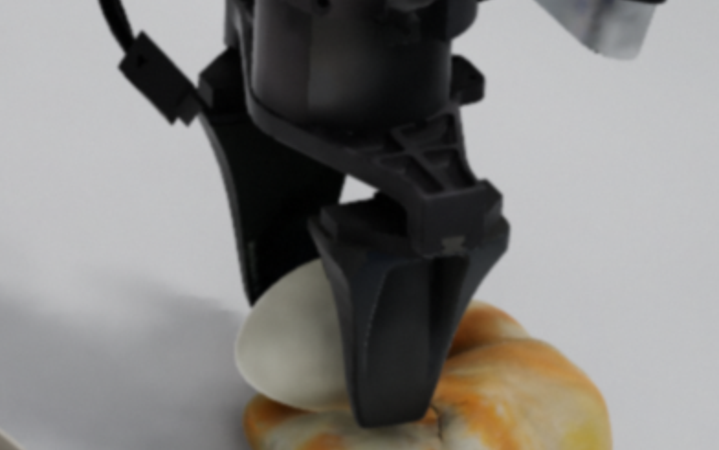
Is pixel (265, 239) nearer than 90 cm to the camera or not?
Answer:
no
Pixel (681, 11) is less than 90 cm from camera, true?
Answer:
no
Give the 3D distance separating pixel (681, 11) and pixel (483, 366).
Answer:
roughly 34 cm
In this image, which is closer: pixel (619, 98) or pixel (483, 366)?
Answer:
pixel (483, 366)
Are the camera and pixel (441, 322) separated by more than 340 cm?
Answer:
no
